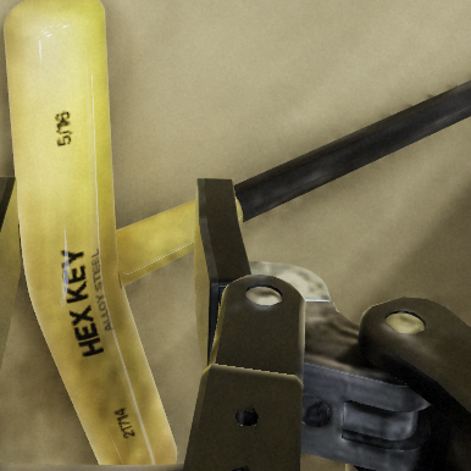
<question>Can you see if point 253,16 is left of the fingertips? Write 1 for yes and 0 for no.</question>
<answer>0</answer>
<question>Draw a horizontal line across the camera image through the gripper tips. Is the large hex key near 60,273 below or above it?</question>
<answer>Below</answer>
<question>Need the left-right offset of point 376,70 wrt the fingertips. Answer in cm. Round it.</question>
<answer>Right 7 centimeters</answer>
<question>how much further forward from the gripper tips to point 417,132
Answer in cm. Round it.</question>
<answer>Approx. 7 centimeters</answer>
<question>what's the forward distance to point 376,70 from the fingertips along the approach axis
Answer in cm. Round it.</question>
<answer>Approx. 8 centimeters</answer>
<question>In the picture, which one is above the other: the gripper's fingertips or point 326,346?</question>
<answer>The gripper's fingertips</answer>
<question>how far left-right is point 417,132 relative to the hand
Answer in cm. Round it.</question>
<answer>Right 8 centimeters</answer>
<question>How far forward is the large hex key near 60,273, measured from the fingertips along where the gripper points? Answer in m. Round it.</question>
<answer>Approx. 0.01 meters</answer>
